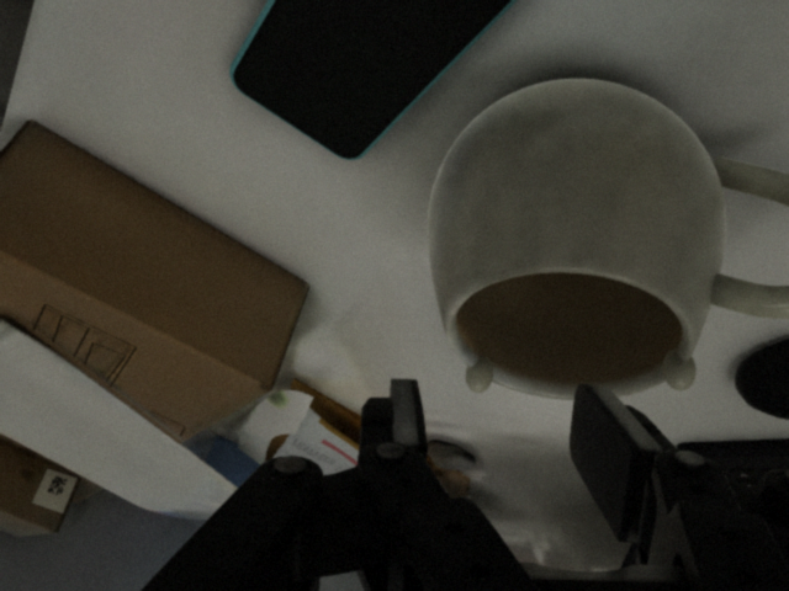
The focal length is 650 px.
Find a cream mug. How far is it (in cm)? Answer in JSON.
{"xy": [528, 294], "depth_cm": 31.4}
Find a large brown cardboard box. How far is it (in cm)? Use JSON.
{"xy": [221, 312], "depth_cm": 37.2}
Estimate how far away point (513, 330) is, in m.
0.297
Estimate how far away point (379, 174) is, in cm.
33.0
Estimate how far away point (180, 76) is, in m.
0.307
